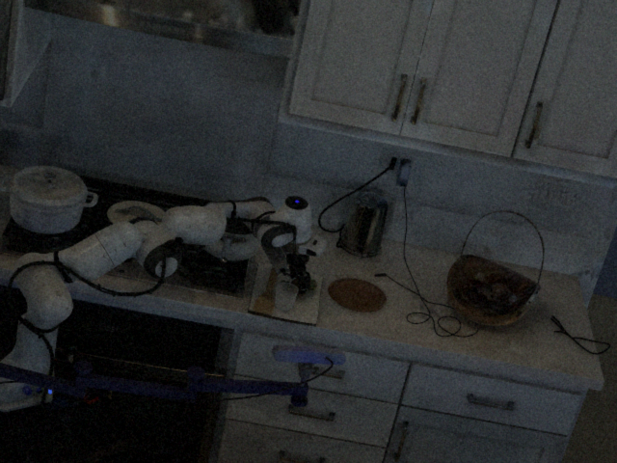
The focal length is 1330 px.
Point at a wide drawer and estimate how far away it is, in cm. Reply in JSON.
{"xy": [517, 403], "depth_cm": 419.0}
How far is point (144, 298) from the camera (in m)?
4.042
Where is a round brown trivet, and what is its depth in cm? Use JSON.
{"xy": [354, 289], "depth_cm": 428.8}
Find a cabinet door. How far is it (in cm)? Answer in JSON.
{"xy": [373, 79], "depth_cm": 402.7}
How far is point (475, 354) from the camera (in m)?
4.107
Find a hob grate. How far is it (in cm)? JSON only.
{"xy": [11, 226], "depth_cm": 413.7}
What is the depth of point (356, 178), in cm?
454.4
